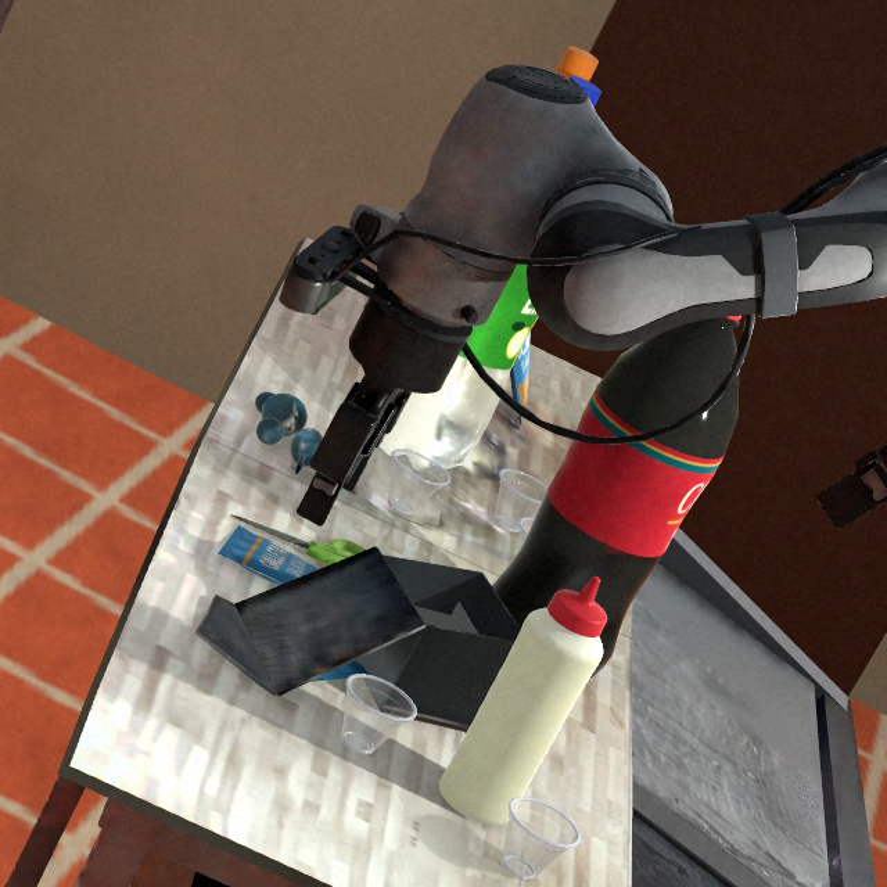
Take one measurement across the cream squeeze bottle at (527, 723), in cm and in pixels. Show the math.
Actual size ≈ 5.3 cm
Opposite edges: (485, 699), (554, 739)
Size in the image = sqrt((554 - 485)^2 + (739 - 699)^2) = 80 px
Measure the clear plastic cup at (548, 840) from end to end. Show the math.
Actual size ≈ 4.7 cm
Opposite edges: (505, 835), (577, 844)
Size in the image = sqrt((577 - 505)^2 + (844 - 835)^2) = 73 px
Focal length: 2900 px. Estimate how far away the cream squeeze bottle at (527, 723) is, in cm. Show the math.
Distance from the camera = focal length * actual size / size in the image = 2900 * 5.3 / 80 = 192.1 cm
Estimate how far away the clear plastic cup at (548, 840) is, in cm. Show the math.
Distance from the camera = focal length * actual size / size in the image = 2900 * 4.7 / 73 = 186.7 cm
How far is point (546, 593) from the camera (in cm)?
214.2
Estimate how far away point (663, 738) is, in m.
2.536
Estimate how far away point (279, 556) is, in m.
2.151
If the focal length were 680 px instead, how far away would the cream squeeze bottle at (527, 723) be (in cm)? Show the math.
Distance from the camera = focal length * actual size / size in the image = 680 * 5.3 / 80 = 45.0 cm
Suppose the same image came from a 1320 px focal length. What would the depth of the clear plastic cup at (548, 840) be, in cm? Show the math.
Distance from the camera = focal length * actual size / size in the image = 1320 * 4.7 / 73 = 85.0 cm
